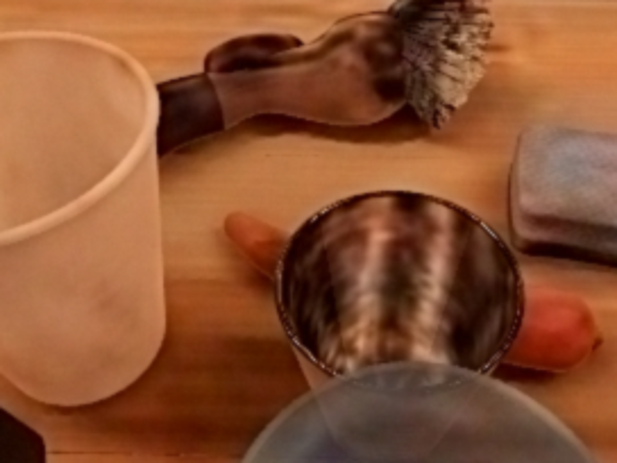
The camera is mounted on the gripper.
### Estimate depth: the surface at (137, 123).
approximately 22.7 cm

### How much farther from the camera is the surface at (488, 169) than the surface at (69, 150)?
approximately 7.9 cm

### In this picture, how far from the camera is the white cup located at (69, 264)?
approximately 19.0 cm

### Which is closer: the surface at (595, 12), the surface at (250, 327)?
the surface at (250, 327)

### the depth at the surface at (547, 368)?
approximately 25.2 cm

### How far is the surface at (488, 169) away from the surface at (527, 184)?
approximately 4.5 cm

